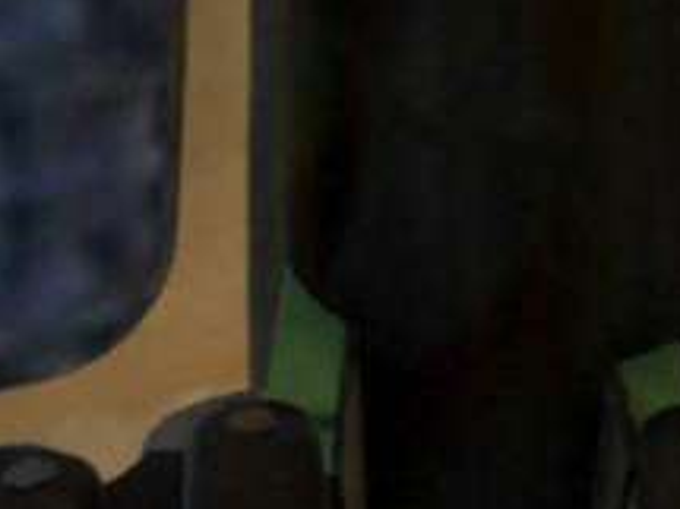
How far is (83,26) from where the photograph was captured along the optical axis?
0.835 ft

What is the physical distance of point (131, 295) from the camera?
0.28m

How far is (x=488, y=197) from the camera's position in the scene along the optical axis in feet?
0.48

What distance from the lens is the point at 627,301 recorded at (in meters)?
0.15

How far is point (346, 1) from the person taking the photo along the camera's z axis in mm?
151

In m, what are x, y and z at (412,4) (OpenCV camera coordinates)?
(0.007, -0.024, 0.145)

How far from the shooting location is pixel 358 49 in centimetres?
15.1

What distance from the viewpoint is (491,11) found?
0.14 metres

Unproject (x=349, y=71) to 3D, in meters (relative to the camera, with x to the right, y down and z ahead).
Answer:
(0.001, -0.018, 0.153)

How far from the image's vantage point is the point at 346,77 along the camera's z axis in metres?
0.15

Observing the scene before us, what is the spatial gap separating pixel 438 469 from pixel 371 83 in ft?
0.13

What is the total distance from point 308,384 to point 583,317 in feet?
0.09

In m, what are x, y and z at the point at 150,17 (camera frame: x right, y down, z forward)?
(-0.032, -0.040, 0.263)

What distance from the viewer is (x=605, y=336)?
0.494ft
